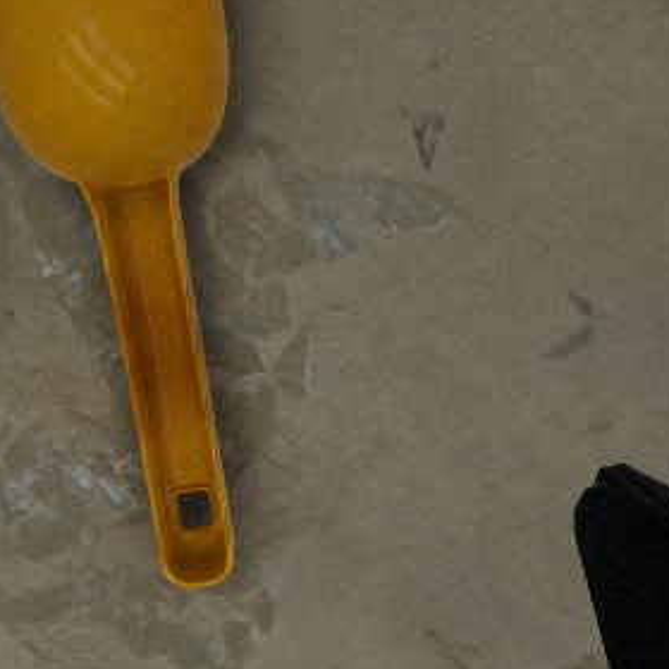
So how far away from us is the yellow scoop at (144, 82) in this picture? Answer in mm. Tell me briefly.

262 millimeters from the camera.

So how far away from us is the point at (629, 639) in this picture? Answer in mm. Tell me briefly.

135 millimeters from the camera.

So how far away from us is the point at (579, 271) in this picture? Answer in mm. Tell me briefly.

332 millimeters from the camera.

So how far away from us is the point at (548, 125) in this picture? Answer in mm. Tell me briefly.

319 millimeters from the camera.

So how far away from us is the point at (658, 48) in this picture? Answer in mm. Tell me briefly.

315 millimeters from the camera.

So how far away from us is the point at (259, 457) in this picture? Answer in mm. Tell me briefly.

343 millimeters from the camera.

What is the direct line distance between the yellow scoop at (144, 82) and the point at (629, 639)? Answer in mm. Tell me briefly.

Close to 174 millimeters.

